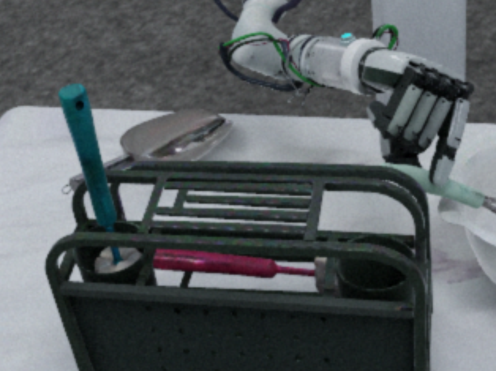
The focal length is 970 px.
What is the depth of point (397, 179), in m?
0.965
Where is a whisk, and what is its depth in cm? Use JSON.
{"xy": [468, 191], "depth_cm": 101.4}
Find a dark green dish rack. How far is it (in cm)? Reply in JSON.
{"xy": [383, 354], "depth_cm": 89.0}
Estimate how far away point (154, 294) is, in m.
0.881
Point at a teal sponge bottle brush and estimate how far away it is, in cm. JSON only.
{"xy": [84, 122], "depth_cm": 83.5}
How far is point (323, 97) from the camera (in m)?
2.666
